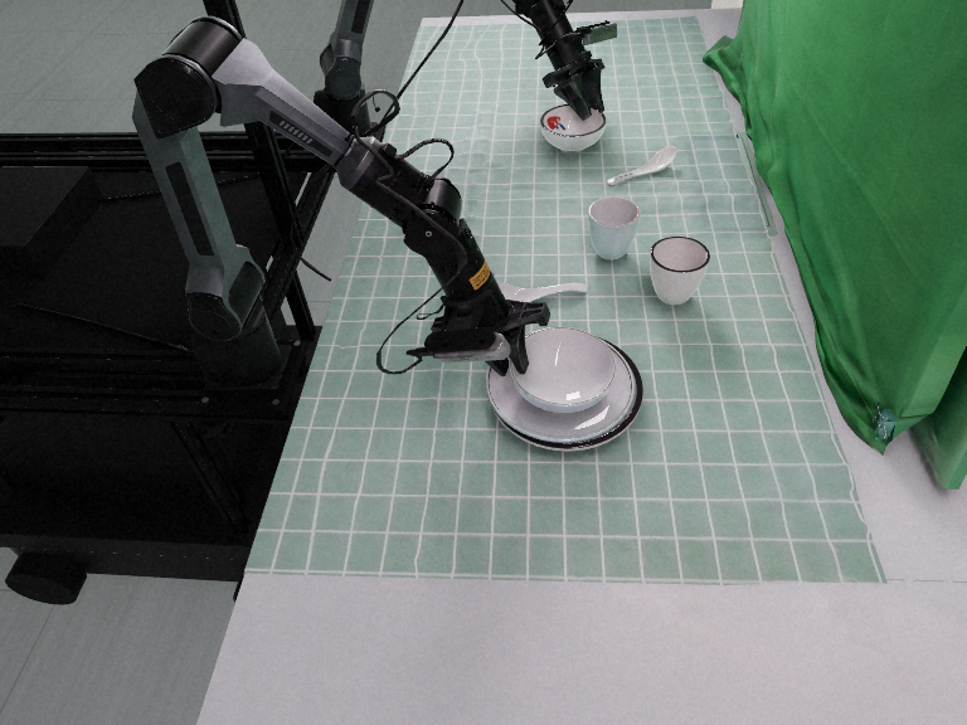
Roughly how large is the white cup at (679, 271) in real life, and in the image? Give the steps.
True span: about 9.1 cm
Edge pixels: (679, 236), (679, 304)
Apparent span = 304 - 236 = 68 px
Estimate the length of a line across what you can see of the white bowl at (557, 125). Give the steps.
True span: about 10.6 cm
Edge pixels: (541, 129), (604, 129)
Apparent span = 604 - 541 = 63 px
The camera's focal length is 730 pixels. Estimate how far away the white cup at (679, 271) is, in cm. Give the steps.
Distance = focal length * true span / apparent span = 730 * 9.1 / 68 = 97.7 cm
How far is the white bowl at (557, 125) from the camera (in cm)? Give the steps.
Distance = focal length * true span / apparent span = 730 * 10.6 / 63 = 122.8 cm
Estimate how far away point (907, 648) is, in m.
0.674
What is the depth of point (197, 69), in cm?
61.6
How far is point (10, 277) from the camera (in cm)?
119.3
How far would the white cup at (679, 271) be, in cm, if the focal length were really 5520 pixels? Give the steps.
Distance = focal length * true span / apparent span = 5520 * 9.1 / 68 = 738.7 cm
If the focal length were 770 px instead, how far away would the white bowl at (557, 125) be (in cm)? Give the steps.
Distance = focal length * true span / apparent span = 770 * 10.6 / 63 = 129.6 cm
